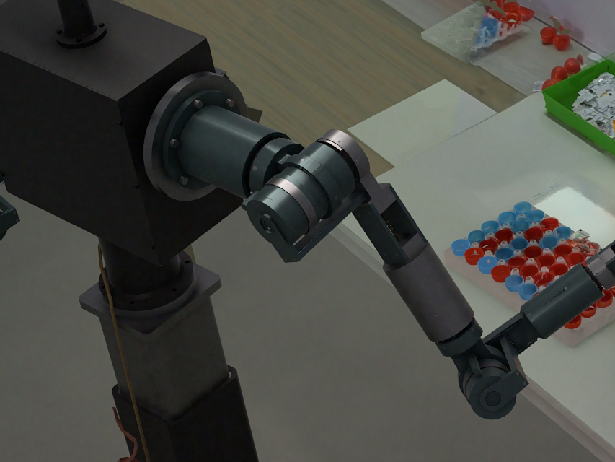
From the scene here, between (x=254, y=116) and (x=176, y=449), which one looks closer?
(x=176, y=449)

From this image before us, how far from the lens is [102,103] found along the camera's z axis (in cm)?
287.8

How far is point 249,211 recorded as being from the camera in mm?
2782

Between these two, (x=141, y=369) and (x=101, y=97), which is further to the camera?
(x=141, y=369)

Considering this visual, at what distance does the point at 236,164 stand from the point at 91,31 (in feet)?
0.983

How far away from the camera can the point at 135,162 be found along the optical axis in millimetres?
2909

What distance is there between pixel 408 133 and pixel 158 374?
2.710 ft

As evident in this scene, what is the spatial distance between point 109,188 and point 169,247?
110 millimetres

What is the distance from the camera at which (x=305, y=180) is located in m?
2.762

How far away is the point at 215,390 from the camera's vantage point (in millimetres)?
3318

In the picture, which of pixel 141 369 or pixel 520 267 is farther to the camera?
pixel 520 267

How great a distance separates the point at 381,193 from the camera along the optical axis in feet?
9.281

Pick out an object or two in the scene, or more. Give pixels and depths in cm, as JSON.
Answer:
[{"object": "white sheet", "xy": [448, 105], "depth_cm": 391.9}, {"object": "plastic capsule holder", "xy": [600, 319], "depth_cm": 339.1}]

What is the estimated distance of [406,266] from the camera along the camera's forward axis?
2842 millimetres

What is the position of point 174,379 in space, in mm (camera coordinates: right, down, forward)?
(-187, 208, 3251)

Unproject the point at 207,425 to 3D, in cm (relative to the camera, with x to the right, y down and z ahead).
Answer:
(-14.4, 28.0, 332.3)

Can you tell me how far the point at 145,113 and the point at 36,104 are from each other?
0.604ft

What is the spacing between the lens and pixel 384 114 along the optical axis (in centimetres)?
392.9
